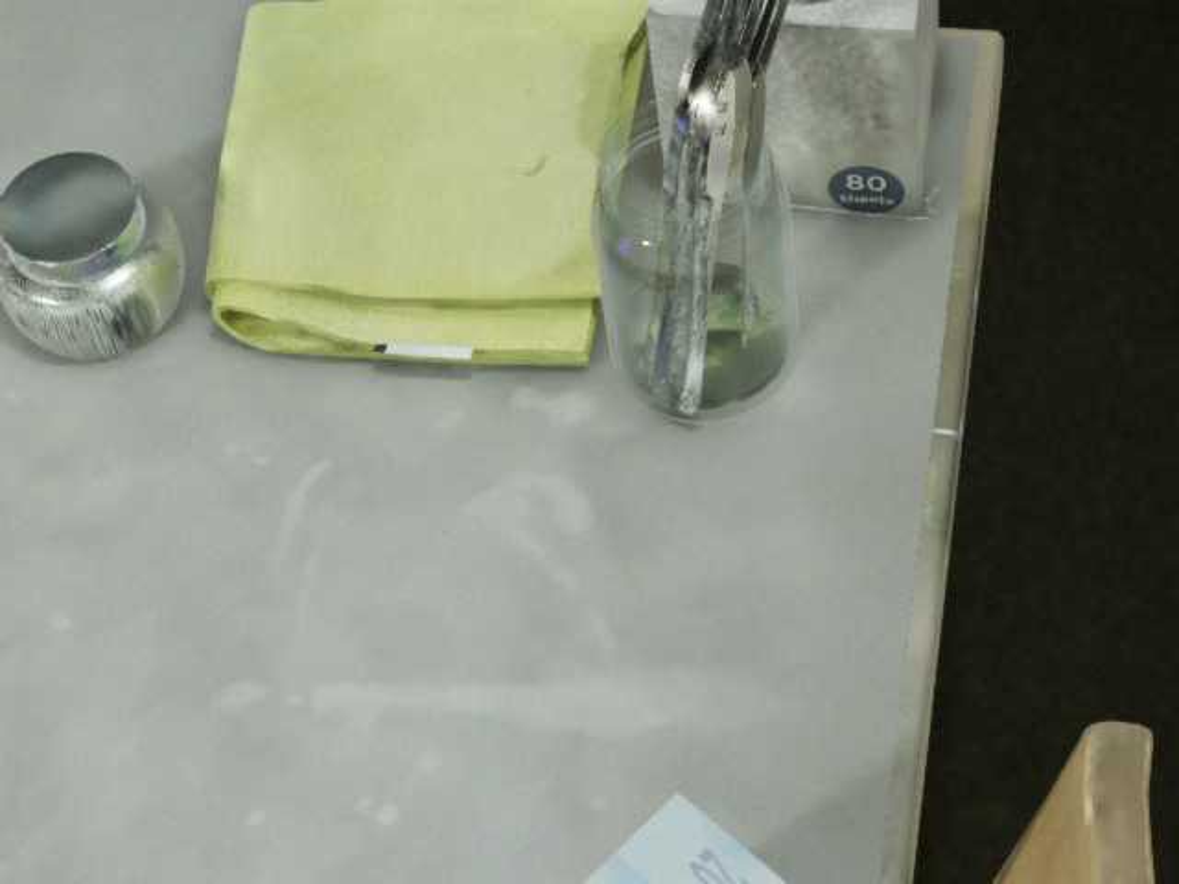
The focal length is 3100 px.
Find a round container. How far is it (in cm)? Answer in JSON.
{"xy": [139, 299], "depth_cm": 133.3}
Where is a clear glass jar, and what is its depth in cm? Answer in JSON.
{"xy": [704, 358], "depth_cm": 126.7}
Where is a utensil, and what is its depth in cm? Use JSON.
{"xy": [719, 157], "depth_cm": 120.8}
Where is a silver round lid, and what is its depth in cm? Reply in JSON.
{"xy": [63, 199], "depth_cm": 132.8}
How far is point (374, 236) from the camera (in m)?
1.351
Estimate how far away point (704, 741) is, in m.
1.234
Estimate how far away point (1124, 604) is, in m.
2.121
